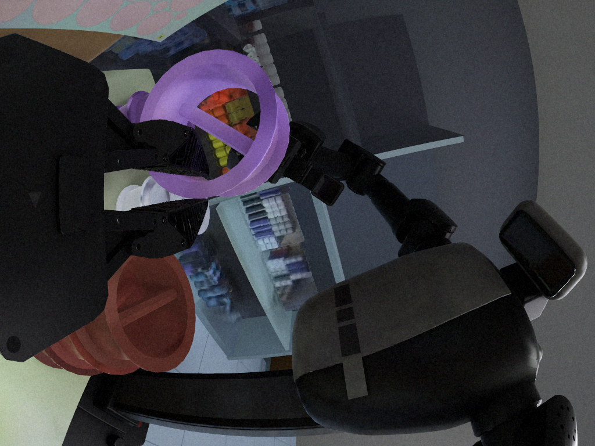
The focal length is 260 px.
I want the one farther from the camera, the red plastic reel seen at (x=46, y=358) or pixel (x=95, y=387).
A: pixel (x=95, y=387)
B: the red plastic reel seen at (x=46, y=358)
A: pixel (x=95, y=387)
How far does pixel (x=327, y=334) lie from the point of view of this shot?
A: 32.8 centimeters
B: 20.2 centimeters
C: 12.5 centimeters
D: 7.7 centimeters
A: 32.8 centimeters
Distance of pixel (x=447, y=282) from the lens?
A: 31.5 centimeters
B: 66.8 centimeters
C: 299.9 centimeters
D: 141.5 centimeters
A: 31.5 centimeters
